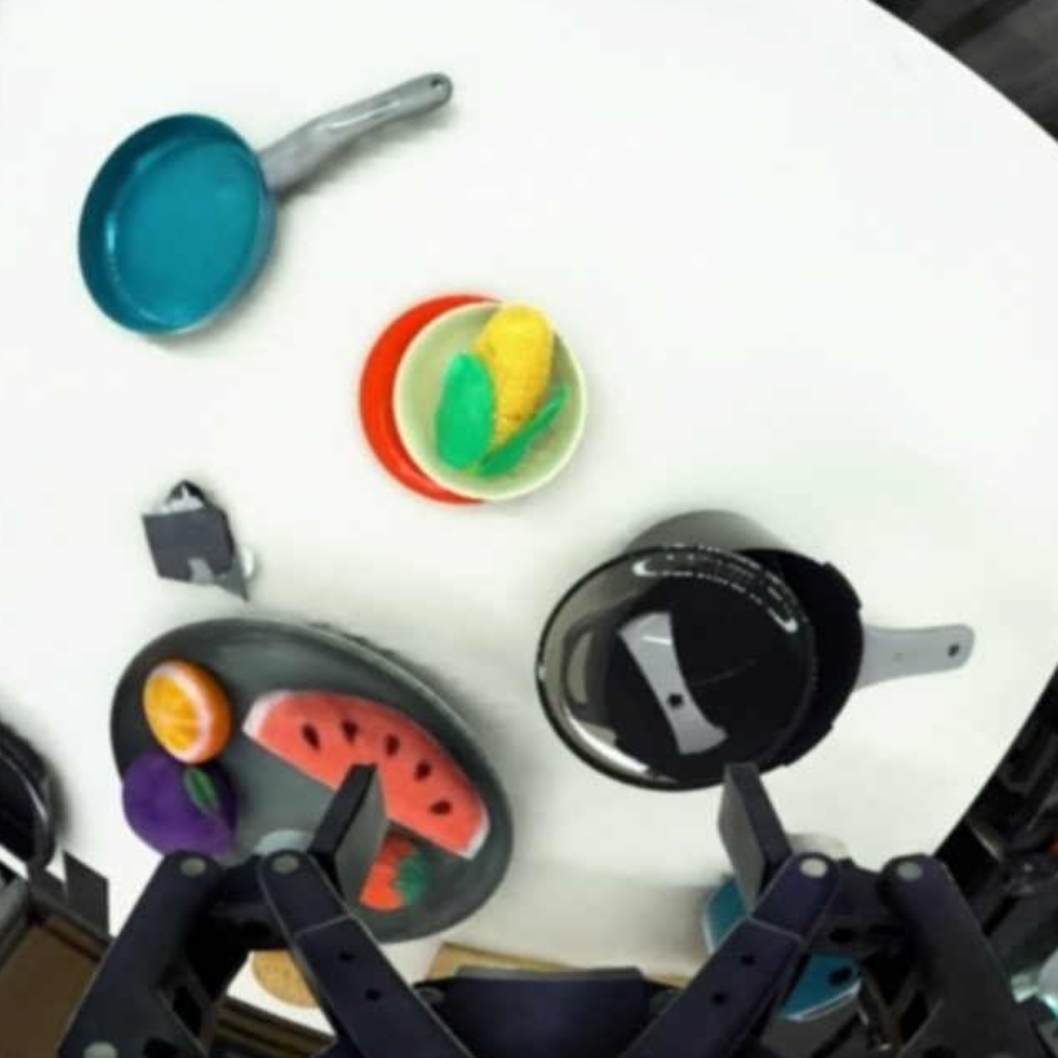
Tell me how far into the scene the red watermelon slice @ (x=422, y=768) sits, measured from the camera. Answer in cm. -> ~27.9 centimetres.
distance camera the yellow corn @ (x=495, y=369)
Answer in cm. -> ~23.9 centimetres.
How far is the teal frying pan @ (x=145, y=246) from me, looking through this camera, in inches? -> ~10.8 inches.
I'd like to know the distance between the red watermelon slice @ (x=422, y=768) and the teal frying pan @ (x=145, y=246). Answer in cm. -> ~30.8 centimetres.
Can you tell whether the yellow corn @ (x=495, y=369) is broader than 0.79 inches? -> Yes.
